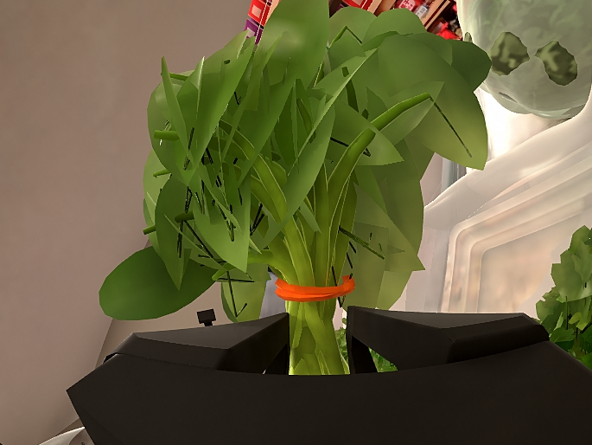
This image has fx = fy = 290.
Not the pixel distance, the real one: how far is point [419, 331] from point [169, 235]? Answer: 8 cm.
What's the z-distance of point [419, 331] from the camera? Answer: 4 cm.
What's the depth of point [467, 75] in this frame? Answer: 9 cm.
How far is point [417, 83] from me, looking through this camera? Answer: 9 cm.
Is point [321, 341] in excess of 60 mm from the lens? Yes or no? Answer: Yes.
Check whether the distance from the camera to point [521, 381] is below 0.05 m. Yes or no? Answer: Yes.
